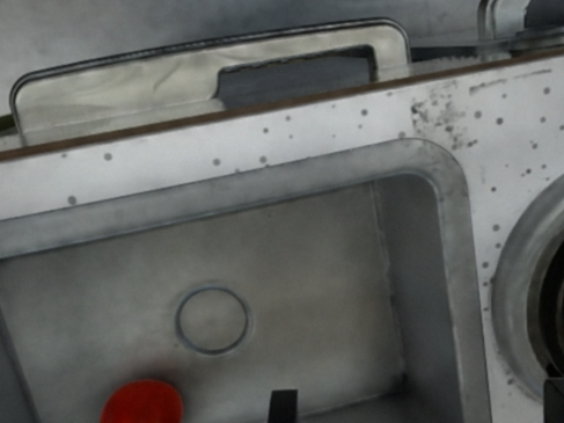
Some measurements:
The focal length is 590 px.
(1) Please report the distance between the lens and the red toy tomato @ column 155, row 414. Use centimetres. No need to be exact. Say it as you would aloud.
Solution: Thirty-one centimetres
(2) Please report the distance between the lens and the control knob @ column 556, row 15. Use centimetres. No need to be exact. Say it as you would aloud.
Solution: Twenty-nine centimetres
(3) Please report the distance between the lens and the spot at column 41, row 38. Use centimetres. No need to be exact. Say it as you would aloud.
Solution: Seventy-four centimetres
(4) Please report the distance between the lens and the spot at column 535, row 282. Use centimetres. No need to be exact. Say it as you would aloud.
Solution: Twenty-six centimetres
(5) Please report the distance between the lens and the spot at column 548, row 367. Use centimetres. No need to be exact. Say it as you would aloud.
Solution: Twenty-seven centimetres
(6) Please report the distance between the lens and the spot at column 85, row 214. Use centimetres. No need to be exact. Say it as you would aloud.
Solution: Twenty-four centimetres
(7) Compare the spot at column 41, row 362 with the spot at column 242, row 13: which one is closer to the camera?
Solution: The spot at column 41, row 362
